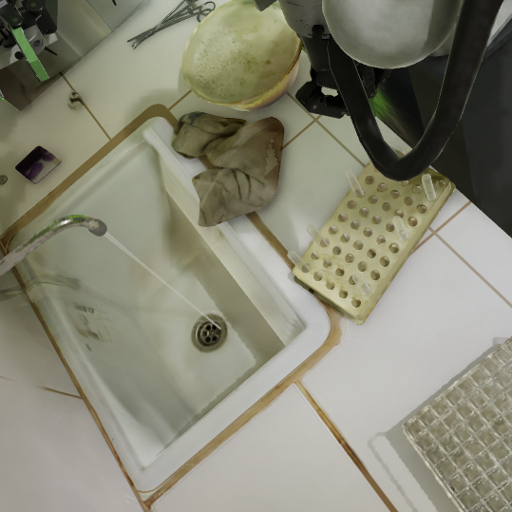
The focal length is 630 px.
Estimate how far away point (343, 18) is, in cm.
41.9
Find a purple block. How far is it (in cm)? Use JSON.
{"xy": [47, 161], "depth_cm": 103.8}
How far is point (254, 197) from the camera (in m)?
0.894
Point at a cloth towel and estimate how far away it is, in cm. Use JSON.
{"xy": [196, 134], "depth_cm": 95.7}
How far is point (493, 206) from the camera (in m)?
1.447
